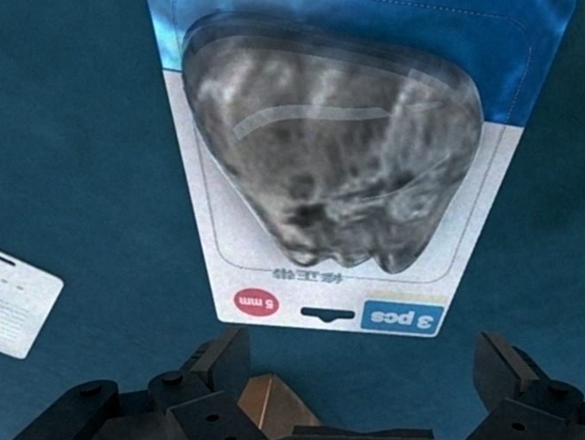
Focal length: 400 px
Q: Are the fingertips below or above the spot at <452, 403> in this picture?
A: Above.
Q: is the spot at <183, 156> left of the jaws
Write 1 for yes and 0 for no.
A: 1
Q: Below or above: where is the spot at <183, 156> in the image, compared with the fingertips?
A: Above.
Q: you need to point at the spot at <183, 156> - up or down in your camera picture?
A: Up.
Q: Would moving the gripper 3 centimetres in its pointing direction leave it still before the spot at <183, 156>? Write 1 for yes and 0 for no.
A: 0
